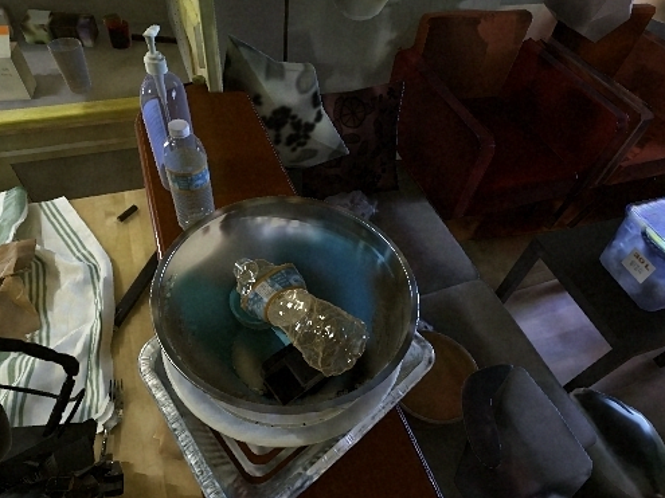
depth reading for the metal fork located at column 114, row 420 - 67cm
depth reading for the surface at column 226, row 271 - 52cm
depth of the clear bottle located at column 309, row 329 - 40cm
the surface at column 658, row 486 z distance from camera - 118cm
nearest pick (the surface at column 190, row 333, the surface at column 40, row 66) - The surface at column 190, row 333
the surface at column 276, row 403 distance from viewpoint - 47cm
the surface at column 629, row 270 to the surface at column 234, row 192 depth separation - 74cm
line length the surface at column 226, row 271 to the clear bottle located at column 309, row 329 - 17cm
